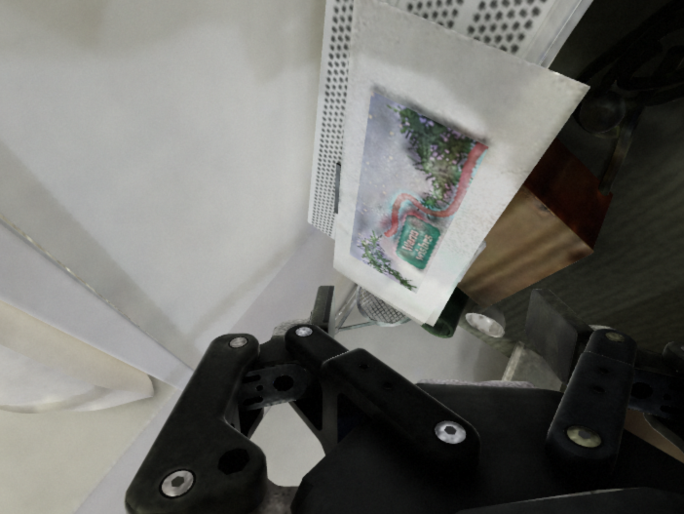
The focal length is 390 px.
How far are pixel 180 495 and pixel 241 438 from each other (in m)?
0.014

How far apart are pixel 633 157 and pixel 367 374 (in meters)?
0.843

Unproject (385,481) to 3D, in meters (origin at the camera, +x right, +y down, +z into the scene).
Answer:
(0.008, 0.042, 0.071)

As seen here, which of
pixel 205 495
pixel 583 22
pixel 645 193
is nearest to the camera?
pixel 205 495

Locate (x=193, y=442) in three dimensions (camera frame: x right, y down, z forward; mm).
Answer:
(-29, 37, 77)

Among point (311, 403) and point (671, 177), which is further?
point (671, 177)

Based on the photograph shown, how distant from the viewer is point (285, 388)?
0.117 meters

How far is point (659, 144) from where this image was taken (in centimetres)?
66.7

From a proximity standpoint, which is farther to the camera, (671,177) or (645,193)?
(645,193)

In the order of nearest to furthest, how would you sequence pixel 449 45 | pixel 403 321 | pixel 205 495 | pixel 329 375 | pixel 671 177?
pixel 205 495 → pixel 329 375 → pixel 449 45 → pixel 671 177 → pixel 403 321

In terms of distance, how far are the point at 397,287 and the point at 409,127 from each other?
0.199m

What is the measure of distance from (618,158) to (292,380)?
815 millimetres

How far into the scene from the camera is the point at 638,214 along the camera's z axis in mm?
779

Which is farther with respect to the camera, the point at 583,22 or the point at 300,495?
the point at 583,22

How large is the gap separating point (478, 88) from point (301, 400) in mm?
170

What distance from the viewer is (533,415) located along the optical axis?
86mm

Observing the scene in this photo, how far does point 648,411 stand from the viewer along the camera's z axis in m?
0.111

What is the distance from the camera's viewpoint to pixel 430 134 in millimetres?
233

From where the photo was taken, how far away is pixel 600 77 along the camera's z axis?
647 millimetres

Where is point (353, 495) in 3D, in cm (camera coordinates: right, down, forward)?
(0.2, 4.3, 6.8)

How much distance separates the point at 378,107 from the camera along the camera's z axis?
242 millimetres

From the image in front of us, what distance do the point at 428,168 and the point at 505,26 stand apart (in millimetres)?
94

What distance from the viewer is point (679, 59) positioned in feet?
1.813
